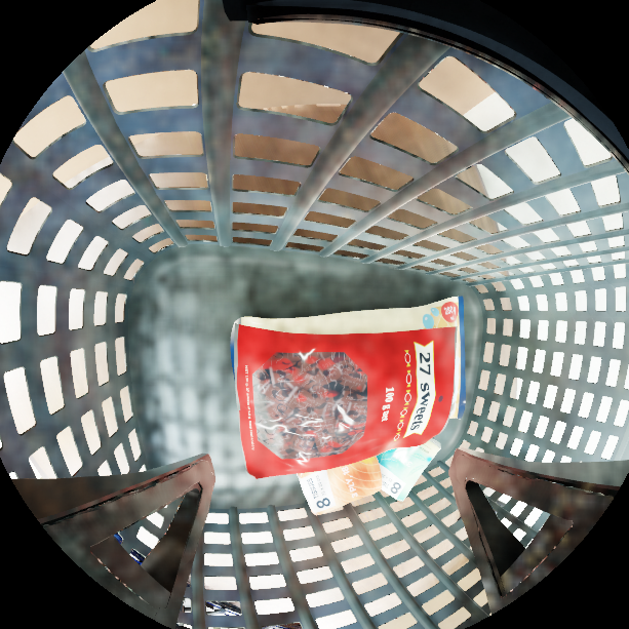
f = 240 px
closer to camera (the spot at (542,343) vs the red candy bag at (351,394)): red candy bag at (351,394)
the grey plastic basket at (195,286) observed depth (meters): 0.162
estimated depth of the spot at (366,190) (meters): 0.085
d(the grey plastic basket at (195,286), the red candy bag at (351,394)) (meters): 0.133
lens-to-spot at (335,43) distance (meters): 0.115
lens-to-spot at (303,512) distance (meters): 0.233
est. distance the spot at (303,512) to the spot at (348,282) (meters): 0.282
the spot at (348,282) vs the spot at (489,514) nearer: spot at (489,514)
